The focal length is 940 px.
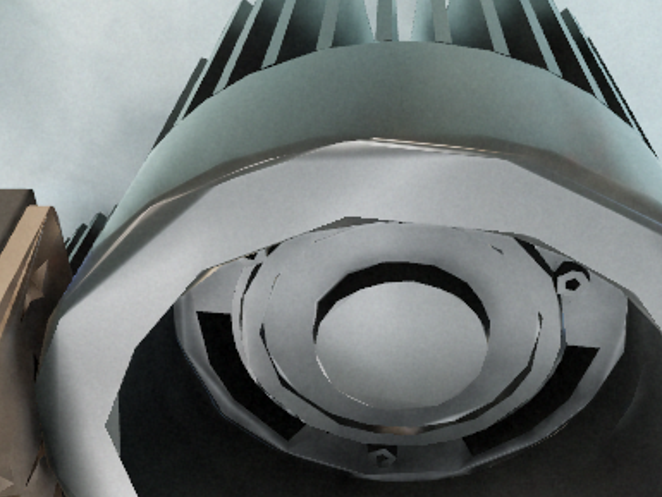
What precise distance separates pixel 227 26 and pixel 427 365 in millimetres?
42

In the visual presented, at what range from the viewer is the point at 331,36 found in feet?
0.257

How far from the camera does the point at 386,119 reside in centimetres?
6.2

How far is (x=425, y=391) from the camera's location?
90 millimetres

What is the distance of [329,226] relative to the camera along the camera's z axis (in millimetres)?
64

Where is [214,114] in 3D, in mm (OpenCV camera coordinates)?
(-9, -10, 74)

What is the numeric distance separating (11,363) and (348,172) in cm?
3.2

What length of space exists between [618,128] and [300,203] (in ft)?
0.092

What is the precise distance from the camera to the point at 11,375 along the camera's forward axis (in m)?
0.074

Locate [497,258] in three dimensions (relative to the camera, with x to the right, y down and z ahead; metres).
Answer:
(0.015, 0.001, 0.084)

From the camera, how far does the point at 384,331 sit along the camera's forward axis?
3.38 inches

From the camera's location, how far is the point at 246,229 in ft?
0.210

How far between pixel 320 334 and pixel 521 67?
0.030 metres

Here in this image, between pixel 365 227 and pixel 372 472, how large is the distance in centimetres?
3.2

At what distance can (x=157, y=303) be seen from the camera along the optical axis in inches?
2.69

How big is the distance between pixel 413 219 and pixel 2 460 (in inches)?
1.42

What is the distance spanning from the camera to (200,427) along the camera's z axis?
93 mm

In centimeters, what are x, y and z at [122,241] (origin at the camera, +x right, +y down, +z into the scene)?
(-1.4, 0.0, 6.6)
